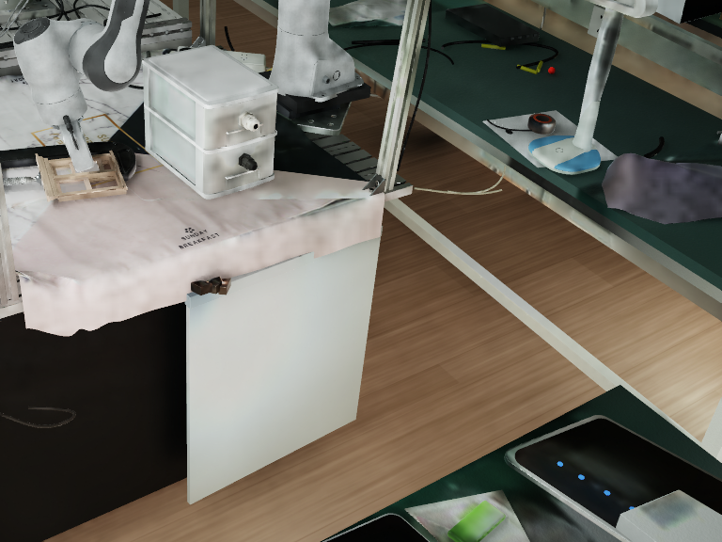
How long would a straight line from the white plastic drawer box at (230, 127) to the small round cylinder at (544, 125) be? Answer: My estimate is 0.78 m.
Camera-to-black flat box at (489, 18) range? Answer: The depth is 2.71 m.
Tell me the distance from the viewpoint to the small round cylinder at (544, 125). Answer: It's roughly 2.17 m from the lens.
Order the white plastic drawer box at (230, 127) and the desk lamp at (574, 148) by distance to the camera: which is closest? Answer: Pretty sure it's the white plastic drawer box.
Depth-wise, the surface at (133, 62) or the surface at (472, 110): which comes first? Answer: The surface at (133, 62) is nearer.
